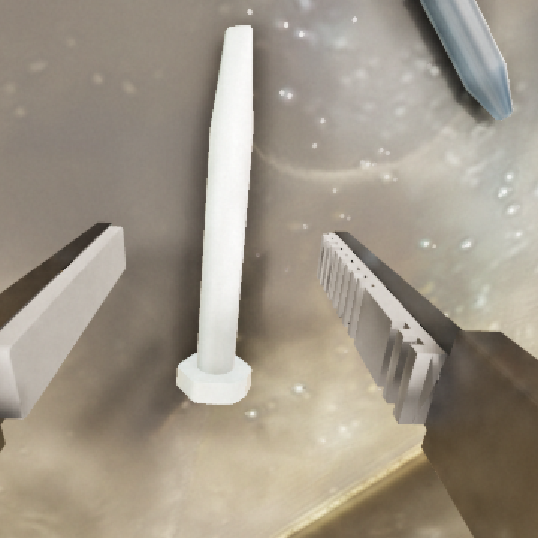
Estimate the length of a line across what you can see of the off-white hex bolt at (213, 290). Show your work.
True span ≈ 12.9 cm
Edge pixels: (213, 403), (215, 94)
Apparent span = √((215 − 213)² + (403 − 94)²) = 309 px
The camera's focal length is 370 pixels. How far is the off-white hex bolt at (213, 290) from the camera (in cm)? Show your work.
Distance from the camera = focal length × true span ÷ apparent span = 370 × 12.9 ÷ 309 = 15.4 cm
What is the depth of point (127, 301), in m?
0.183
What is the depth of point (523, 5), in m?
0.153
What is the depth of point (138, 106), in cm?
15.9
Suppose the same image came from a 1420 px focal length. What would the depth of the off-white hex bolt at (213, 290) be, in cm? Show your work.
Distance from the camera = focal length × true span ÷ apparent span = 1420 × 12.9 ÷ 309 = 59.3 cm
